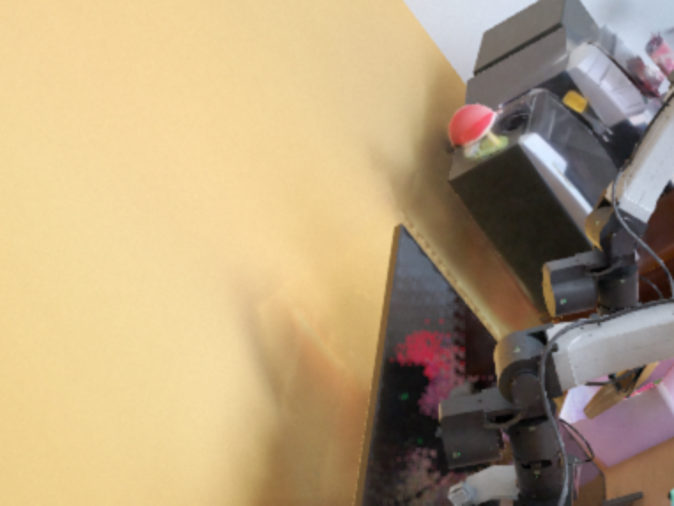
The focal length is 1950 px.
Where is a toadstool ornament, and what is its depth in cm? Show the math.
Pixel: (474, 121)
Endpoints: (463, 106), (487, 157)
Span in pixels = sqrt((487 - 463)**2 + (157 - 106)**2) = 56 px
Real span ~ 9.1 cm
Distance from the camera = focal length * real span / span in pixels = 1950 * 9.1 / 56 = 316.9 cm
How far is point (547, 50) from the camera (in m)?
3.416
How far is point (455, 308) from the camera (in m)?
2.669
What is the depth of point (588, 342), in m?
2.063
